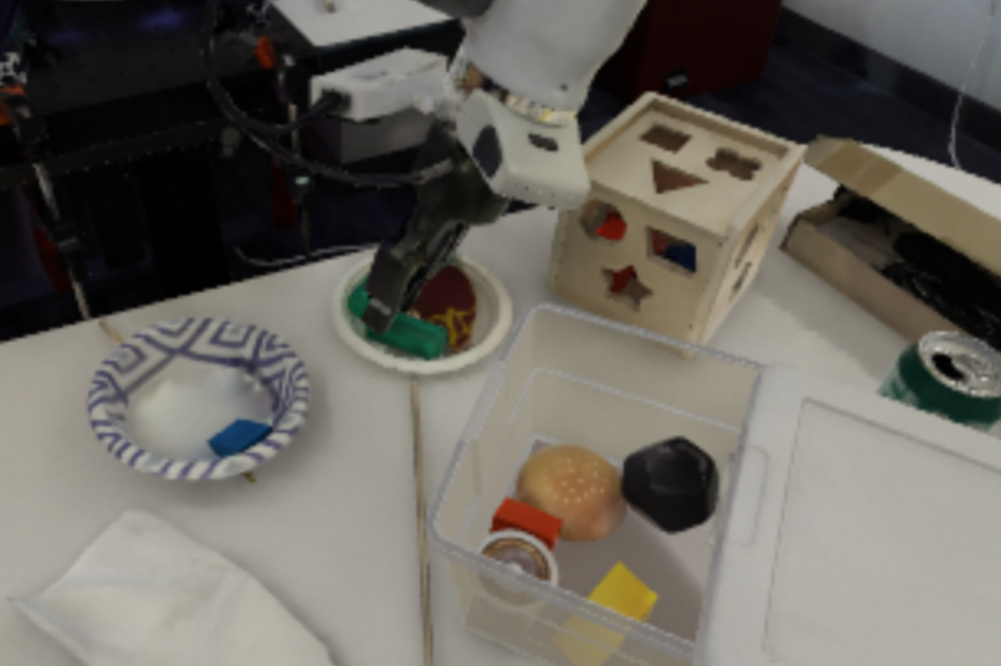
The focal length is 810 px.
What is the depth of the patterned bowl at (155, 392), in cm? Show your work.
True span ≈ 14.8 cm
Opposite edges: (89, 398), (311, 398)
Span in pixels = 311 - 89 = 222 px
Distance from the camera = focal length · true span / span in pixels = 810 · 14.8 / 222 = 54.0 cm
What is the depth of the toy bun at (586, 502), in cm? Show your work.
True span ≈ 7.3 cm
Opposite edges: (532, 452), (616, 530)
Span in pixels = √((616 - 532)² + (530 - 452)²) = 115 px
Distance from the camera = focal length · true span / span in pixels = 810 · 7.3 / 115 = 51.4 cm
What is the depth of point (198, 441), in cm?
57.0
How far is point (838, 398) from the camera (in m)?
0.455
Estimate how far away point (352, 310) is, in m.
0.673
